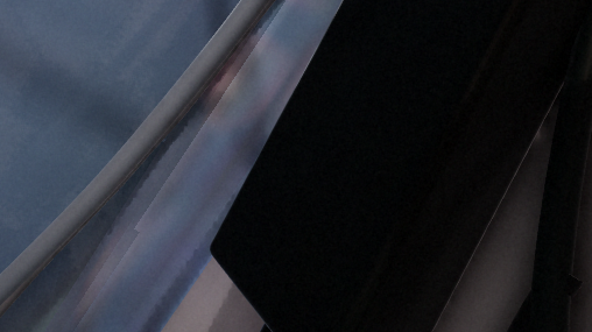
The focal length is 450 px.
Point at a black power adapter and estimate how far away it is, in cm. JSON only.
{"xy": [392, 228], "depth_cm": 8.6}
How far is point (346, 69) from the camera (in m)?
0.114
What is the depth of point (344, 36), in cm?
12.0
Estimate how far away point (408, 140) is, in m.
0.091
